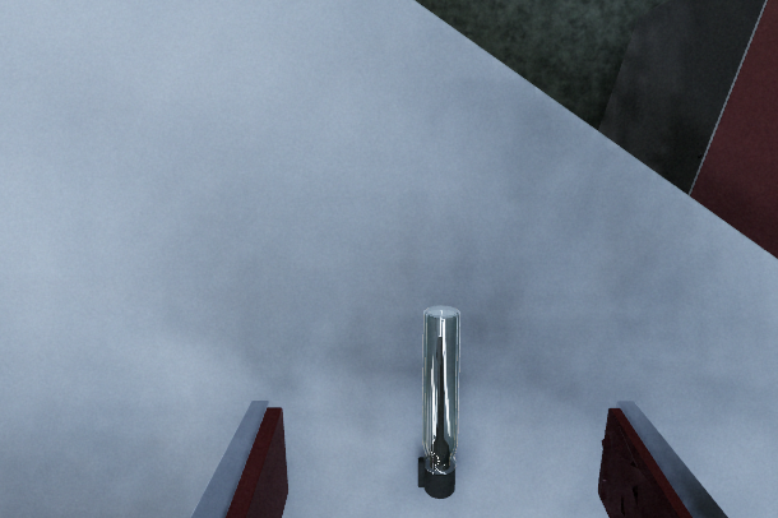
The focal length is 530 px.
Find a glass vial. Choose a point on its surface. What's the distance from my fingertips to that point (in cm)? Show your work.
Where the fingertips would meet: at (441, 449), depth ≈ 11.0 cm
Glass vial: at (436, 347), depth ≈ 12.4 cm
Ahead = object depth - fingertip depth = 12.4 - 11.0 = 1.4 cm
Right of the fingertips ≈ 0.0 cm
Down from the fingertips ≈ -1.8 cm
Straight-line distance = √(ahead² + right² + down²) = √(1.4² + 0.0² + (-1.8)²) = 2.3 cm
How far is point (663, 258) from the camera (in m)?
0.126
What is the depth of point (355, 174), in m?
0.127
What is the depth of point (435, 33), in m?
0.120
